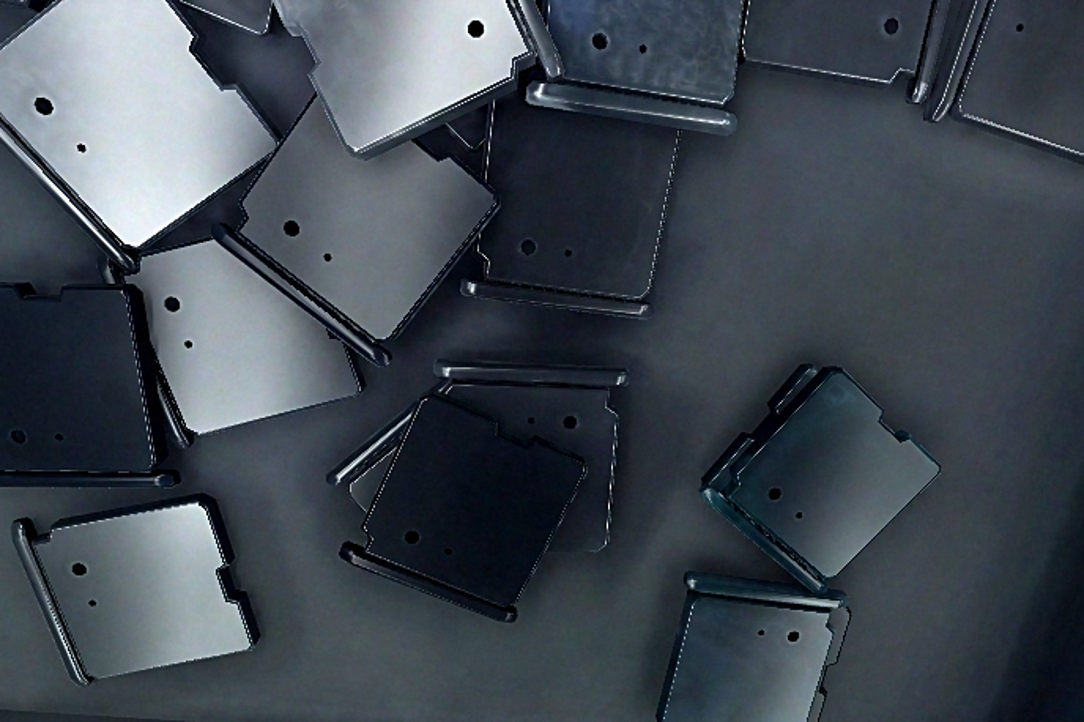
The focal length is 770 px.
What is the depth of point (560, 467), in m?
0.16
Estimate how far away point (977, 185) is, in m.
0.17
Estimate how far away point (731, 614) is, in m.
0.18
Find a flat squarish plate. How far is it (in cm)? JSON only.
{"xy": [54, 344], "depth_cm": 14.8}
